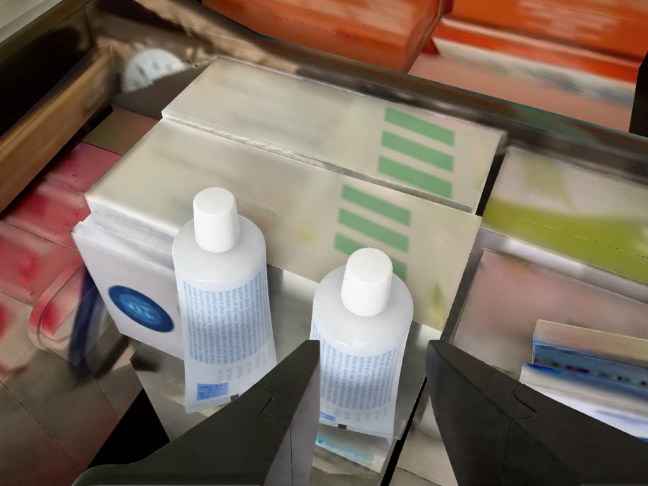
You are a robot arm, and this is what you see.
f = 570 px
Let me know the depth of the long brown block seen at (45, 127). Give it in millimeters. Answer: about 359 millimeters
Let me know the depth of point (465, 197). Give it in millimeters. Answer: about 280 millimeters
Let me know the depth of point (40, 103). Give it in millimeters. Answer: about 360 millimeters
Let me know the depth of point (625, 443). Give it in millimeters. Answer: about 89 millimeters
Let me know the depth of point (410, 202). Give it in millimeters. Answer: about 277 millimeters
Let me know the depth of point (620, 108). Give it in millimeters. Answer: about 437 millimeters
